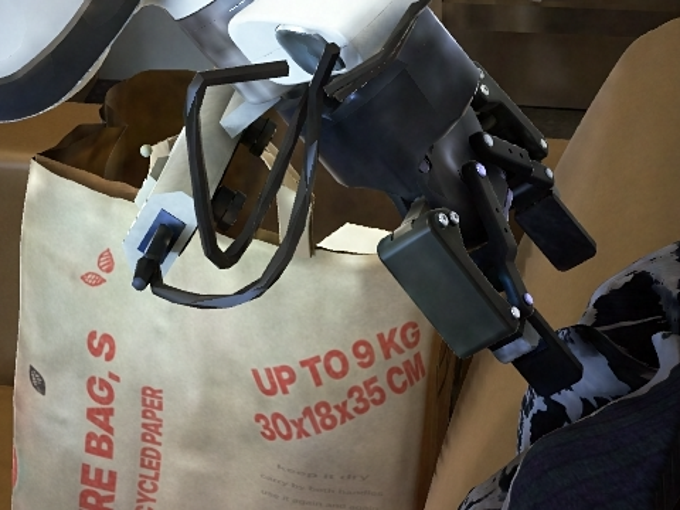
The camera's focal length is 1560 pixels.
**Question:** is pixel <561, 414> behind pixel <342, 128> depth-wise
**Answer:** yes

**Question:** Check whether pixel <155, 505> lies at a greater depth than pixel <479, 6>.
**Answer:** no

**Question:** What's the z-distance of pixel <633, 98> from the camera in cm?
**Answer:** 104.0 cm

**Question:** Estimate the camera's range to pixel <367, 441>. Use cm.
**Answer:** 100.1 cm

**Question:** Say the depth of pixel <99, 274>. Use cm.
**Answer:** 100.2 cm

**Question:** Can you estimate how far pixel <633, 98> is from pixel <561, 414> in cm?
**Answer:** 38.9 cm

**Question:** How far is it from pixel <155, 505> over to pixel <99, 274> in cm?
**Answer:** 17.9 cm

